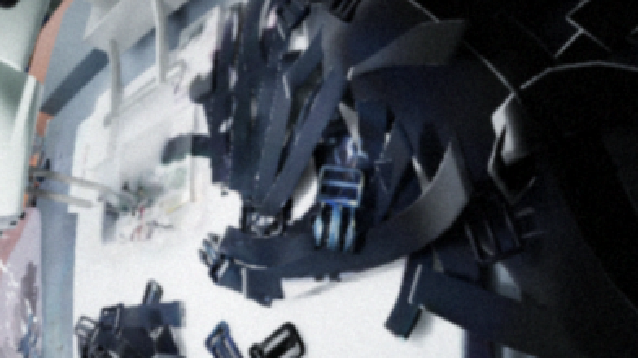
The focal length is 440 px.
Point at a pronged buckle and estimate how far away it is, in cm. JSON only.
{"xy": [318, 230], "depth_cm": 24.0}
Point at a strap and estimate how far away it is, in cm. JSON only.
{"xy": [161, 357], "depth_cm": 29.0}
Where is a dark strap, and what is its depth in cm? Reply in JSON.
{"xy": [433, 223], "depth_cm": 18.4}
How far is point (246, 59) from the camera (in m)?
0.335
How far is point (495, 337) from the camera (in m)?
0.167
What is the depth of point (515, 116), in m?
0.135
